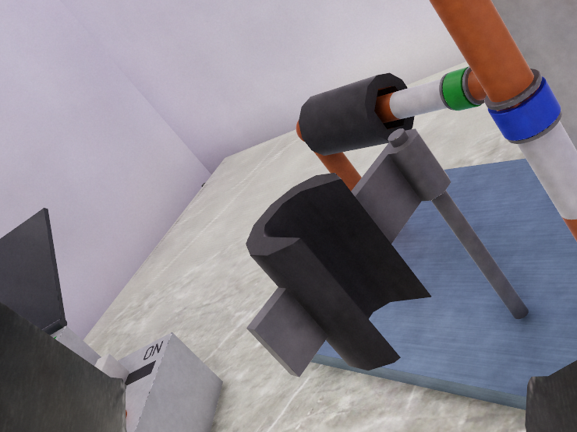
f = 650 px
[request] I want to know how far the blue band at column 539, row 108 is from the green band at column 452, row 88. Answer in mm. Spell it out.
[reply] one hundred nineteen millimetres
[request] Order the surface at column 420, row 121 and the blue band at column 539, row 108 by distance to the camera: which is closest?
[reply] the blue band at column 539, row 108
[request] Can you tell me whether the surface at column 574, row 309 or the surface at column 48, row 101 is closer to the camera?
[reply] the surface at column 574, row 309
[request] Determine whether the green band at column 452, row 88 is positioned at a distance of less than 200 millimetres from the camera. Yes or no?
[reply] no
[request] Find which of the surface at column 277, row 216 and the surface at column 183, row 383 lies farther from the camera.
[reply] the surface at column 183, row 383
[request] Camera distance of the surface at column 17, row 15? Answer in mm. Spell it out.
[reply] seven hundred ninety-five millimetres
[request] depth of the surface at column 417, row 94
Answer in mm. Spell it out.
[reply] three hundred fifty-three millimetres
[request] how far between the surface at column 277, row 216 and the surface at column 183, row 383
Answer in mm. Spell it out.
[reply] two hundred eighteen millimetres
